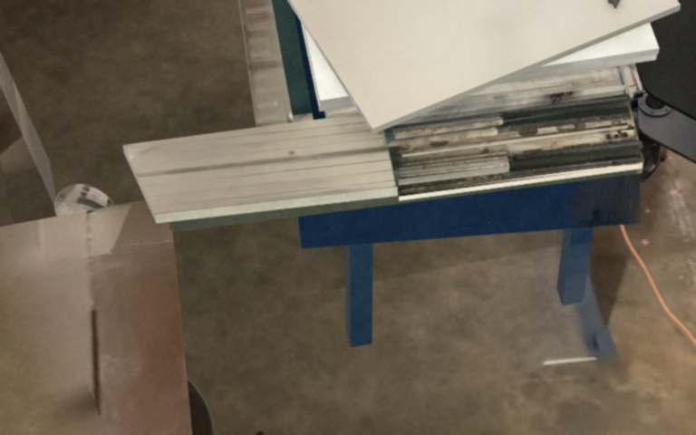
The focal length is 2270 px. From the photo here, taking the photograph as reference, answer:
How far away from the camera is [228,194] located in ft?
14.48

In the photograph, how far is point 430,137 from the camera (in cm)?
454.2

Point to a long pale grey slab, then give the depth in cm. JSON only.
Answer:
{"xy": [316, 167], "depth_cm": 445.4}

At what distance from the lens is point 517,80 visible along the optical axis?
15.091 ft

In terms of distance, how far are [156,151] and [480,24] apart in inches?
28.18

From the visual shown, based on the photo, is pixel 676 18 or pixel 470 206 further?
pixel 676 18

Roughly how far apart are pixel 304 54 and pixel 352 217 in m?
0.35

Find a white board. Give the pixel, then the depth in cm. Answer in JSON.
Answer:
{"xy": [636, 38], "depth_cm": 462.3}

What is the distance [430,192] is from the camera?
445.8 centimetres

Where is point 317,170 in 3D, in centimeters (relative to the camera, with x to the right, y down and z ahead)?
(-6.0, -9.2, 444.8)

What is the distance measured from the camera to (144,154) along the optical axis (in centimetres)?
448.1

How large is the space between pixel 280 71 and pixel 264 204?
35.0 centimetres

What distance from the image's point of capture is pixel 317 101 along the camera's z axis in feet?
14.96

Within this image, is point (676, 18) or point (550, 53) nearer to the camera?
point (550, 53)

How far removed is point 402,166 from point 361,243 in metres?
0.36

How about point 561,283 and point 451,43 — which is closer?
point 451,43

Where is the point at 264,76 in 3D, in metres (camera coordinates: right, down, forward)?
(-0.171, -0.287, 4.615)

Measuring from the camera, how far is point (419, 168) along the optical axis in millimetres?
4470

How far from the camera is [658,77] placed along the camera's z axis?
5085 millimetres
